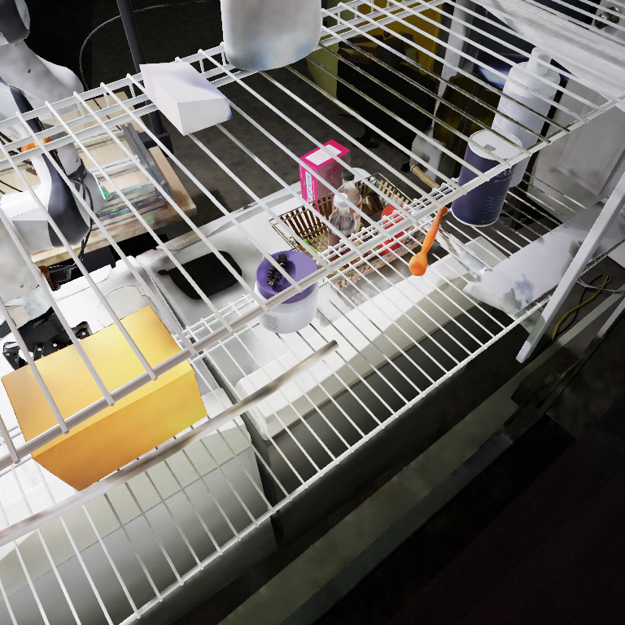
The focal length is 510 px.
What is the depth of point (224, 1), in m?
0.43
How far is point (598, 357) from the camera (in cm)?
148.9
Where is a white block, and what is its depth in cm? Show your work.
Pixel: (190, 95)
Edges: (162, 113), (202, 76)
Size in pixels = sqrt((202 - 162)^2 + (113 - 76)^2) = 54 px
Physical size: about 4.6 cm
Depth = focal length * physical size / size in pixels = 510 * 4.6 / 54 = 43.4 cm
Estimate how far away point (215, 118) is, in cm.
41.5
